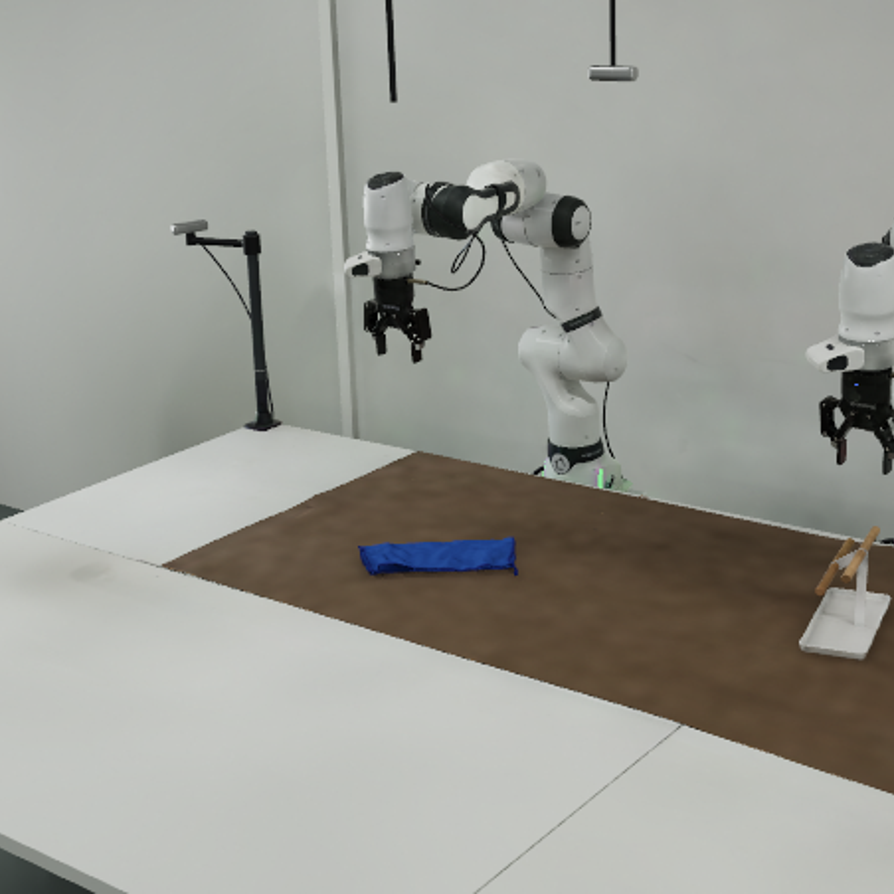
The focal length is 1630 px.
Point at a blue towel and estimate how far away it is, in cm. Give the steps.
Location: (384, 558)
Edges: (360, 556), (515, 556)
Size in the image = 515 − 360 = 155 px
Physical size ≈ 29.1 cm
Distance from the camera = focal length × physical size ÷ size in the image = 1630 × 29.1 ÷ 155 = 306.0 cm
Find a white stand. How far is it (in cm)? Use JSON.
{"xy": [847, 625], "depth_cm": 268.2}
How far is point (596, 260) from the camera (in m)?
3.93
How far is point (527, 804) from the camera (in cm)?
221.0
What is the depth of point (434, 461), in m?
3.61
